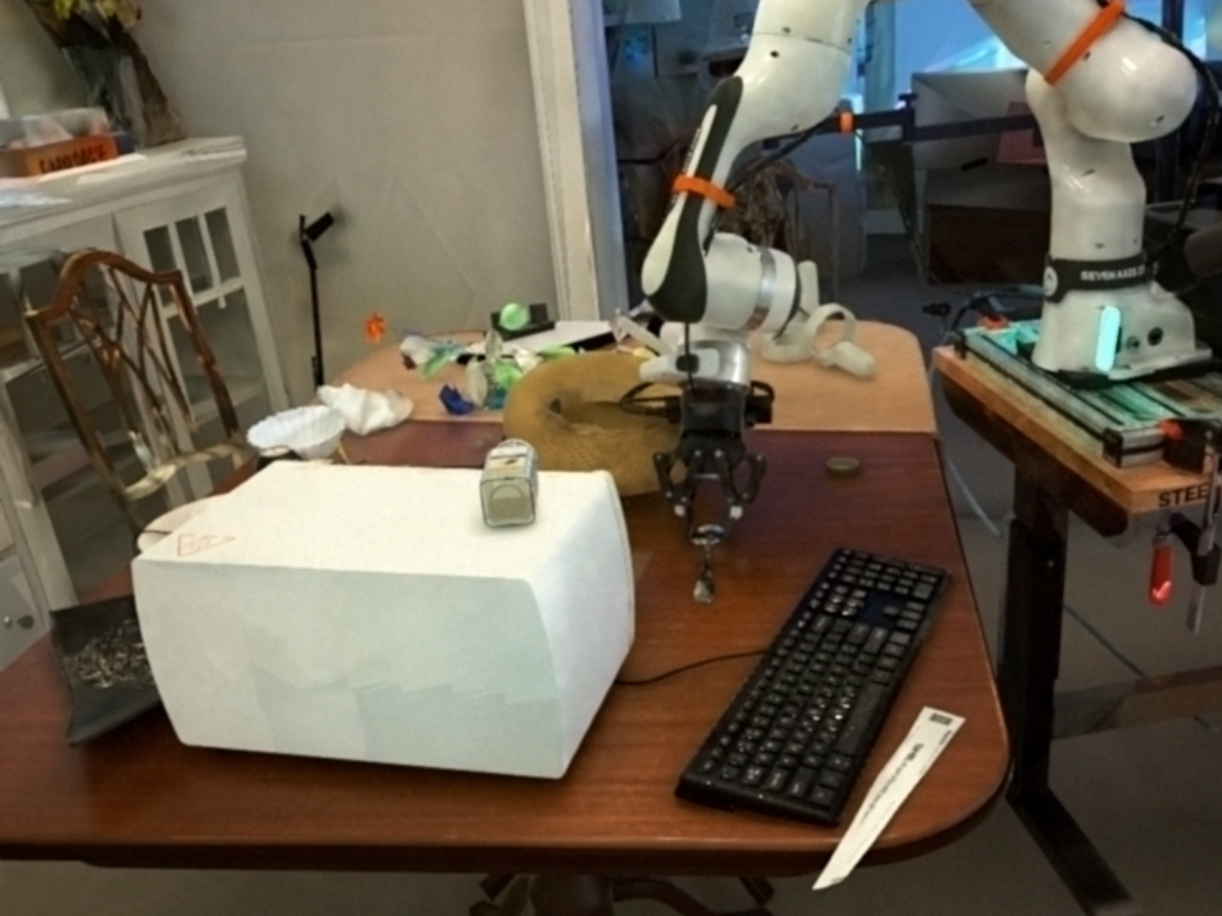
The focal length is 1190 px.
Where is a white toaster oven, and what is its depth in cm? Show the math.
Pixel: (295, 614)
Edges: (138, 612), (634, 627)
Apparent span = √((634 − 138)² + (627 − 612)²) = 496 px
Physical span ≈ 42.2 cm
Depth = focal length × physical span / apparent span = 1190 × 42.2 / 496 = 101.2 cm
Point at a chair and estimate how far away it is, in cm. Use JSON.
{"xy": [231, 428], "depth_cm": 264.6}
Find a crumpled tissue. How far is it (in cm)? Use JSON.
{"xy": [367, 406], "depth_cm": 184.1}
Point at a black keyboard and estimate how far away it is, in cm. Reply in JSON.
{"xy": [883, 618], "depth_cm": 119.5}
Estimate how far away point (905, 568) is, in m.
1.285
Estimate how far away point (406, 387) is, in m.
2.057
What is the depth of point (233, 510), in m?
1.054
